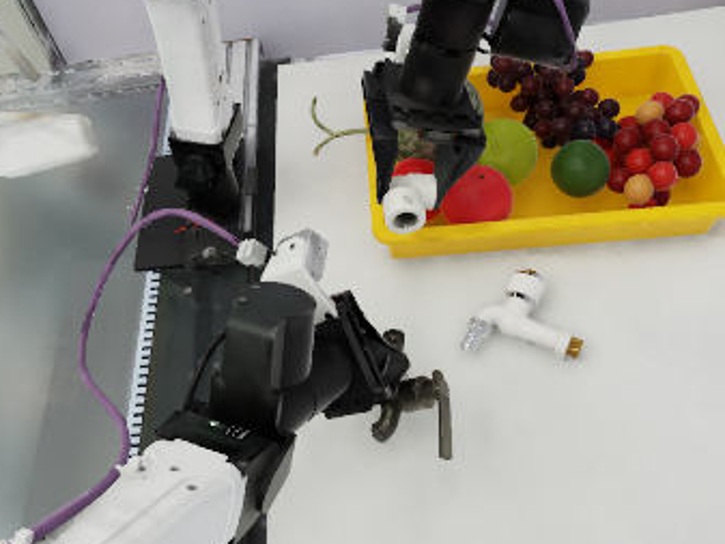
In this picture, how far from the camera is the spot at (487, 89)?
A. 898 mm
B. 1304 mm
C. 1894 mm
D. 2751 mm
A. 898 mm

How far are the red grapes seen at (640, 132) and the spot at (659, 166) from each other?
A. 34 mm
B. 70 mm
B. 70 mm

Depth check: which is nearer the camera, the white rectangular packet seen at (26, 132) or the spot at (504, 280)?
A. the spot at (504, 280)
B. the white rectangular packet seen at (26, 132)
A. the spot at (504, 280)

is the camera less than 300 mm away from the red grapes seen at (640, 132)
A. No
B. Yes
A. No

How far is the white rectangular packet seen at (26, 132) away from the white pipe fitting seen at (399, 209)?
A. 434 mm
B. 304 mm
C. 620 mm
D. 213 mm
C. 620 mm

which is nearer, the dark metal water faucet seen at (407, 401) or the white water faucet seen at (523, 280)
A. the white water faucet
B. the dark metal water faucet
B. the dark metal water faucet

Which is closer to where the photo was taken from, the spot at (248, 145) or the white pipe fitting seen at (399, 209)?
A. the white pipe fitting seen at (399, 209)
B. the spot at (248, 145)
A. the white pipe fitting seen at (399, 209)

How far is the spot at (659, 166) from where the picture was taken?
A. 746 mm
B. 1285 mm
A. 746 mm

